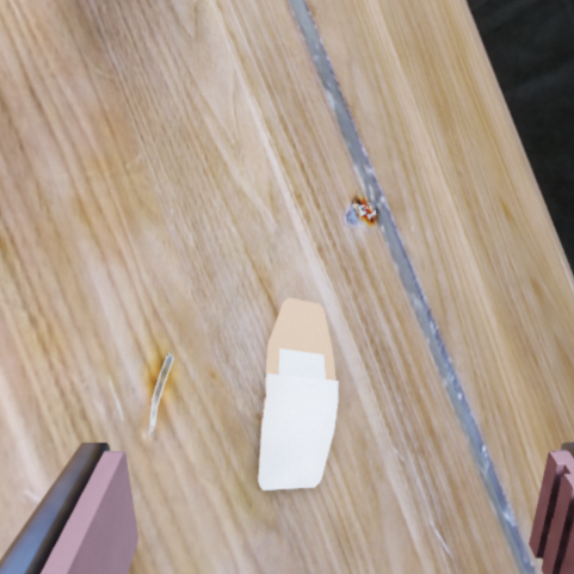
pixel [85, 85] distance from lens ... 226mm
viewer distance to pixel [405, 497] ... 315mm
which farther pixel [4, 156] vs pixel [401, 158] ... Pixel [401, 158]
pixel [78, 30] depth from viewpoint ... 226mm
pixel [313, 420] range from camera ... 276mm
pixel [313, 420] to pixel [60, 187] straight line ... 185mm
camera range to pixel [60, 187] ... 215mm
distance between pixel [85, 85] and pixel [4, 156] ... 56mm
